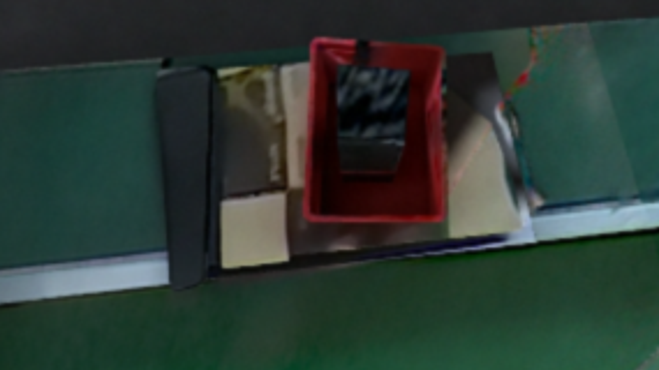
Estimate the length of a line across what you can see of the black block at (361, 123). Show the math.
Actual size ≈ 8.4 cm
Edge pixels: (337, 123), (406, 123)
Size in pixels = 406 - 337 = 69 px
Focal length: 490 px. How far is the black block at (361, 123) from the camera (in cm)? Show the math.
Distance = focal length · actual size / size in pixels = 490 · 8.4 / 69 = 59.7 cm
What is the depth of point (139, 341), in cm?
70.3
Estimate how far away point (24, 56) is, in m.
1.66
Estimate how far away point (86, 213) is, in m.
0.76
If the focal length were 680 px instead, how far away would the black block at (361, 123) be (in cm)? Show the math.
Distance = focal length · actual size / size in pixels = 680 · 8.4 / 69 = 82.8 cm
